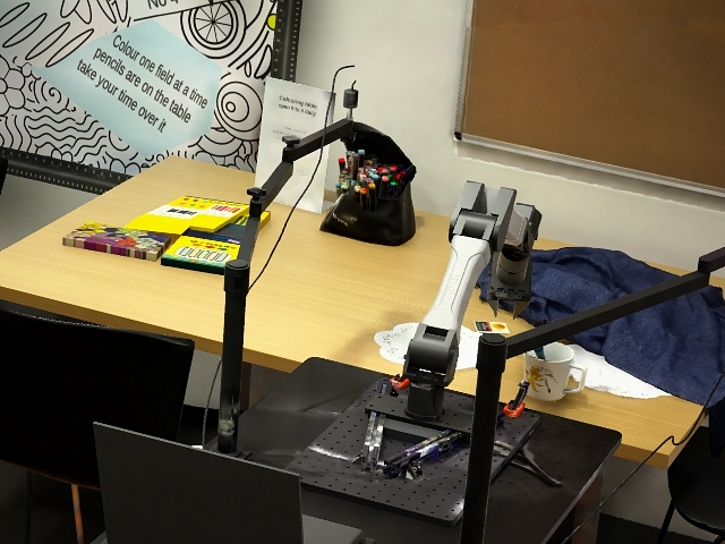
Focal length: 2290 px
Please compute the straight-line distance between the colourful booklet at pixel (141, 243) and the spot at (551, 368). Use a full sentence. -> The distance of the colourful booklet at pixel (141, 243) from the spot at (551, 368) is about 1.03 metres.
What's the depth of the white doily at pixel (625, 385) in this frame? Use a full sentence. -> The white doily at pixel (625, 385) has a depth from the camera of 4.36 metres.
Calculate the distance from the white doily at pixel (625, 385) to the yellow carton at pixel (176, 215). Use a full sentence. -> The distance separating the white doily at pixel (625, 385) and the yellow carton at pixel (176, 215) is roughly 1.14 metres.
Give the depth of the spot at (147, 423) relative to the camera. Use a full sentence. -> Relative to the camera, the spot at (147, 423) sits at a depth of 4.35 metres.
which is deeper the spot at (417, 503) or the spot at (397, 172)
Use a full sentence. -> Between the spot at (417, 503) and the spot at (397, 172), the greater distance from the camera belongs to the spot at (397, 172).
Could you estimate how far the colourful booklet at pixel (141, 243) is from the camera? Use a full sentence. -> The range from the camera to the colourful booklet at pixel (141, 243) is 4.81 metres.
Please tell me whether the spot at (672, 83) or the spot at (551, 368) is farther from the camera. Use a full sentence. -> Of the spot at (672, 83) and the spot at (551, 368), the one with the larger depth is the spot at (672, 83).
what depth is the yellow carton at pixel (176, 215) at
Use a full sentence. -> The range from the camera to the yellow carton at pixel (176, 215) is 4.96 metres.
